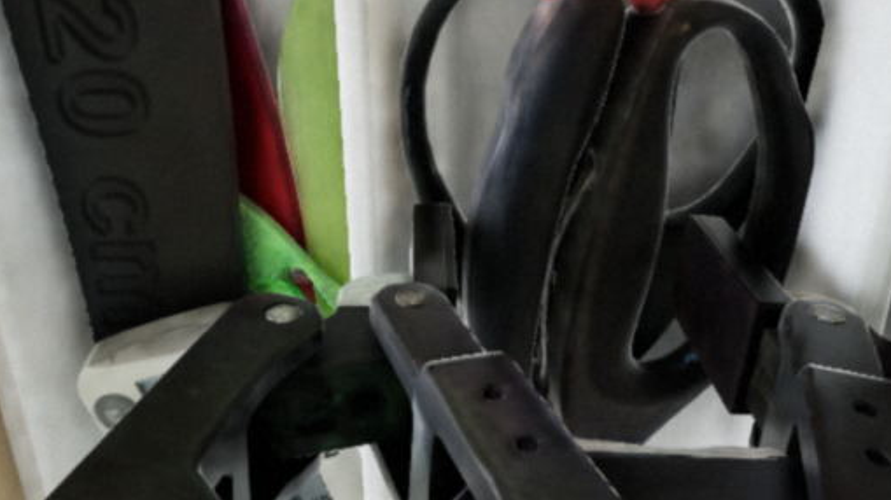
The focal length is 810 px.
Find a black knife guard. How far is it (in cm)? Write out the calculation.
Location: (130, 196)
Endpoints: (33, 114), (227, 61)
Size in pixels = sqrt((227 - 33)^2 + (114 - 61)^2) = 201 px
True size ≈ 4.8 cm
Distance from the camera = focal length * true size / size in pixels = 810 * 4.8 / 201 = 19.3 cm
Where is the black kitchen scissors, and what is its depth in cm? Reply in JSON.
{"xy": [512, 226], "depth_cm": 15.5}
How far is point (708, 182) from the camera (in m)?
0.186
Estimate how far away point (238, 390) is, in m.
0.098
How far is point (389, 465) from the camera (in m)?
0.120
